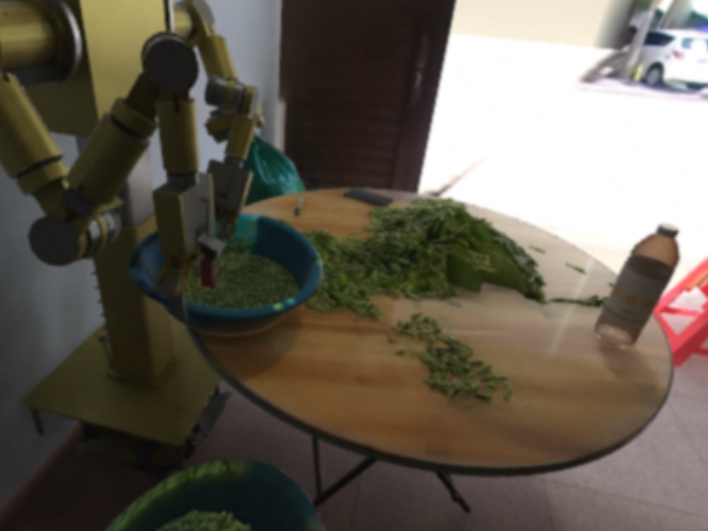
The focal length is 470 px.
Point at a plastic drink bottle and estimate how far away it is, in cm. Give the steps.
Position in the image: (651, 281)
Endpoints: (610, 344), (670, 224)
Apparent size = sqrt((670 - 610)**2 + (344 - 224)**2) = 134 px
True size ~ 27.0 cm
Distance = focal length * true size / apparent size = 470 * 27.0 / 134 = 94.7 cm
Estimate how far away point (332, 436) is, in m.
0.75
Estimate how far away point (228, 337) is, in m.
0.94
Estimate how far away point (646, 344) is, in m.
1.02
